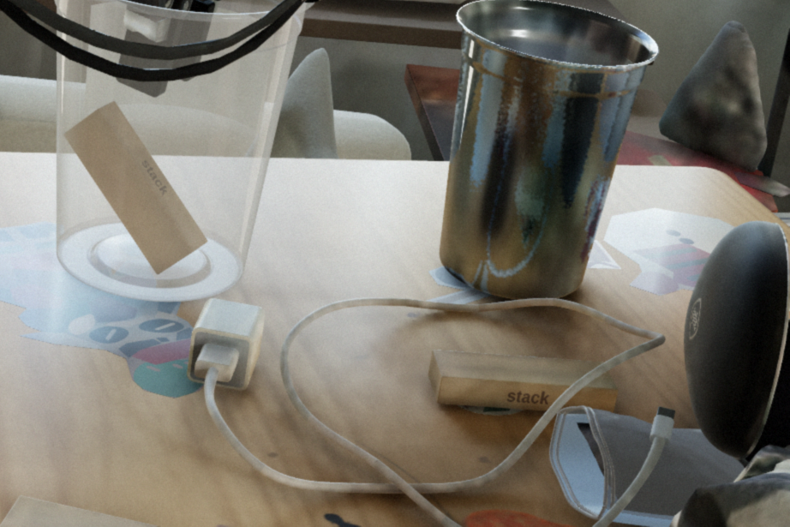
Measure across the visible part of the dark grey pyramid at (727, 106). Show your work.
Actual size: about 13.7 cm
Edge pixels: (704, 153), (754, 52)
Size in pixels = sqrt((754 - 704)^2 + (153 - 52)^2) = 113 px
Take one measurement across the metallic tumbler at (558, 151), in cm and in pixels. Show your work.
Actual size: about 7.7 cm
Edge pixels: (451, 144), (618, 156)
Size in pixels = sqrt((618 - 451)^2 + (156 - 144)^2) = 167 px
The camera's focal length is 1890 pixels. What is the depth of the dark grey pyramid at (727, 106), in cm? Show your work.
Distance = focal length * actual size / size in pixels = 1890 * 13.7 / 113 = 229.1 cm
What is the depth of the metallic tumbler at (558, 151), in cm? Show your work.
Distance = focal length * actual size / size in pixels = 1890 * 7.7 / 167 = 87.1 cm
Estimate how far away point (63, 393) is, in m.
0.74
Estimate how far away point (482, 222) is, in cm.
86.8
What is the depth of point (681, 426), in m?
0.79
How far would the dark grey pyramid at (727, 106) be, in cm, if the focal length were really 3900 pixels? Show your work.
Distance = focal length * actual size / size in pixels = 3900 * 13.7 / 113 = 472.8 cm
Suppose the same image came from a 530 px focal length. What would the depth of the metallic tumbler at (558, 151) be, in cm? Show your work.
Distance = focal length * actual size / size in pixels = 530 * 7.7 / 167 = 24.4 cm
